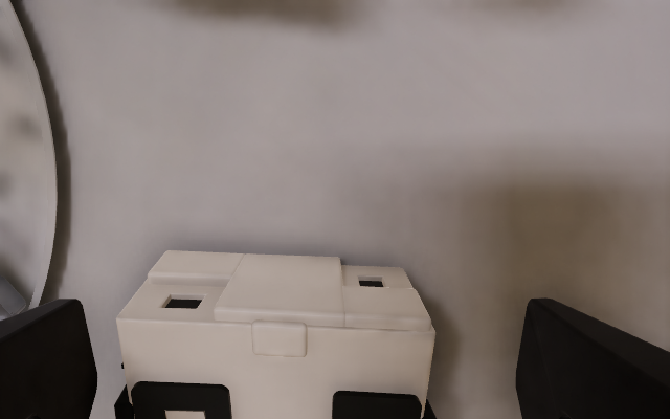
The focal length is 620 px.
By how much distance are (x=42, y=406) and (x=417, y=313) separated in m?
0.045

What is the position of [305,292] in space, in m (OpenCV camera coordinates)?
(-0.004, 0.011, 0.082)

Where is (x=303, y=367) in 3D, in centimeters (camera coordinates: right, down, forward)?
(-0.4, 2.0, 7.8)

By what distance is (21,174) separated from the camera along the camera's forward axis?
0.090 meters

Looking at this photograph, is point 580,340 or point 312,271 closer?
point 580,340

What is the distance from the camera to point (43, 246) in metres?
0.093

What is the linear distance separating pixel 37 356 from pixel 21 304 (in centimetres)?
3.2

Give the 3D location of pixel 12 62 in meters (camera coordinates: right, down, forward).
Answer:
(-0.044, -0.020, 0.085)

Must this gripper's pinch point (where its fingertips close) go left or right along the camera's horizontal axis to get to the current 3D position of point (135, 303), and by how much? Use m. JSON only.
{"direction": "left", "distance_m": 0.022}

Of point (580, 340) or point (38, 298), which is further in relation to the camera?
point (38, 298)

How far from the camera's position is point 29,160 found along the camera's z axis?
0.089 meters

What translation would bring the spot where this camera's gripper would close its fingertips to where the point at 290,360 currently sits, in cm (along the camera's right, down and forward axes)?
(-0.2, 0.2, -0.4)

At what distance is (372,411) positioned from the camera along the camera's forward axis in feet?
0.259

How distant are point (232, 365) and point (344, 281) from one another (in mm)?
21

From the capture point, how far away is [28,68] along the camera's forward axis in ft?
0.274

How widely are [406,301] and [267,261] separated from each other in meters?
0.022

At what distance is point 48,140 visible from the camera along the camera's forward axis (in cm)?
8.7

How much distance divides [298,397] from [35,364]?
3.1cm

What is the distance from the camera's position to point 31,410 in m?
0.065

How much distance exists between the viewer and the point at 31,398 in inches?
2.58

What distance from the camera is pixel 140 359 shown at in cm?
7.7

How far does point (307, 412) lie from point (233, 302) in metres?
0.017

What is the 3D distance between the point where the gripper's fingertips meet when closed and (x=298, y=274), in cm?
0.9
